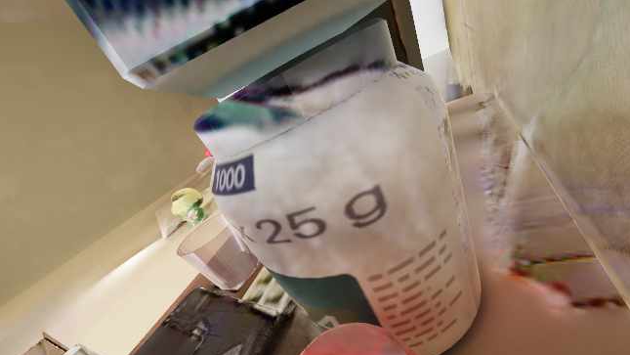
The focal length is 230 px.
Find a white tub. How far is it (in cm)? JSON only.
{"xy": [382, 161], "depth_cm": 7.2}
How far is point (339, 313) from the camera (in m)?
0.11
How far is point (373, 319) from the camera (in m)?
0.10
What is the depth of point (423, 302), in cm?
10.3
